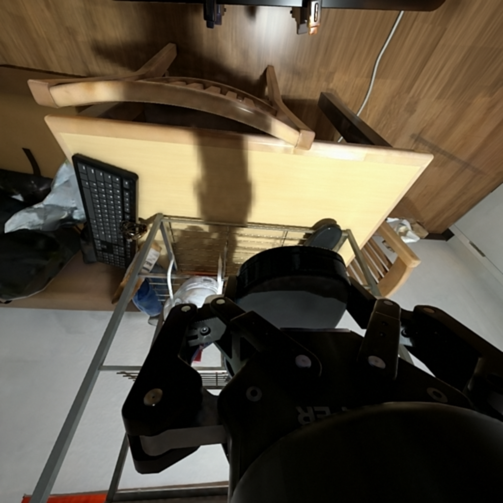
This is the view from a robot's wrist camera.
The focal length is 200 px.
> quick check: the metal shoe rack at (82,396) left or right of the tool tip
Left.
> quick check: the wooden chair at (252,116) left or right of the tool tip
Left.
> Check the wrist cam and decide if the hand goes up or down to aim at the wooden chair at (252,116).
Up.
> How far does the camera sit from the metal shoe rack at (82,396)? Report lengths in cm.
Approximately 32.0 centimeters.
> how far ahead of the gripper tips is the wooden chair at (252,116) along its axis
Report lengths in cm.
Approximately 22.9 centimeters.
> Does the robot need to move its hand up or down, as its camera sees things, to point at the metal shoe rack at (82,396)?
Down.
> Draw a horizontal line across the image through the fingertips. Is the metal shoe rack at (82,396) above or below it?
Below.
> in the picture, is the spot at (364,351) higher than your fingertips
No.
